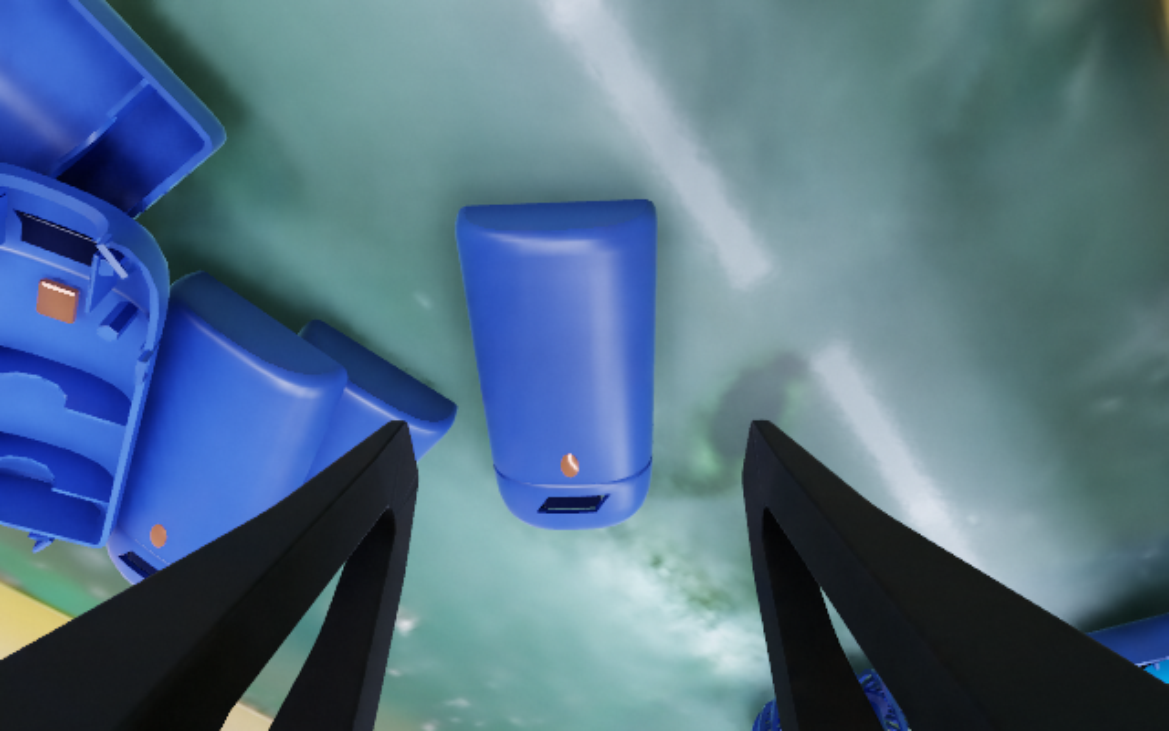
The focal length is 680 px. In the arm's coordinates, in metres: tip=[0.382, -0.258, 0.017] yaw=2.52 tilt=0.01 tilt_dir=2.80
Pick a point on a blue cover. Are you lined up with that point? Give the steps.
Blue cover: at (570, 446)
Going straight down, the gripper lands at: (580, 340)
Error right in the image ≈ -0.003 m
Error up in the image ≈ -0.030 m
Image right, in the arm's axes = (cos(yaw), sin(yaw)) = (cos(2.52), sin(2.52)) = (-0.813, 0.582)
Image up, in the arm's axes = (-sin(yaw), cos(yaw)) = (-0.582, -0.813)
Move = error right · image right + error up · image up = -0.003 · (-0.813, 0.582) + (-0.030) · (-0.582, -0.813) = (0.020, 0.023) m
New position = tip + move = (0.382, -0.258) + (0.020, 0.023) = (0.402, -0.235) m
Distance to move = √(0.020² + 0.023²) = 0.030 m
Lined up (within 0.02 m)? 0.030 ≥ 0.02, so no
